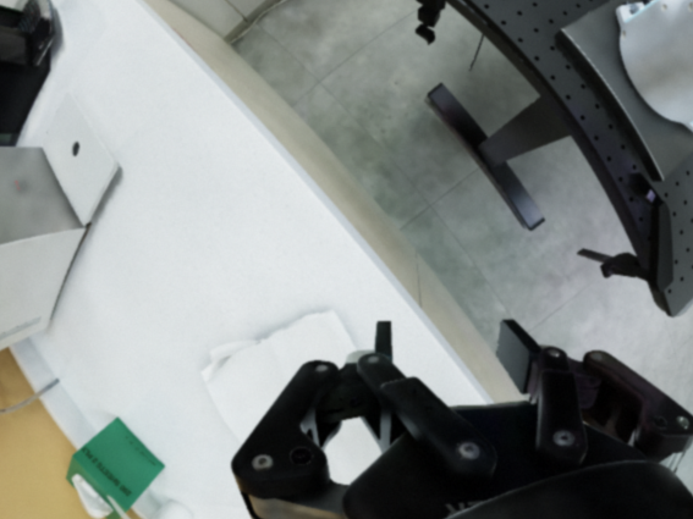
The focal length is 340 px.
The spot at (x=571, y=97) appears at a camera distance of 29 centimeters.
In image space, the end effector points at the spot at (x=671, y=119) after moving up.
In the gripper's forward direction, the gap from the tips to the spot at (x=155, y=325) measures 17 centimeters.
Laterally, the spot at (x=571, y=97) lies away from the gripper tips by 20 centimeters to the right.
The forward offset of the spot at (x=671, y=119) from the gripper's fingertips along the tool axis is 17 centimeters.
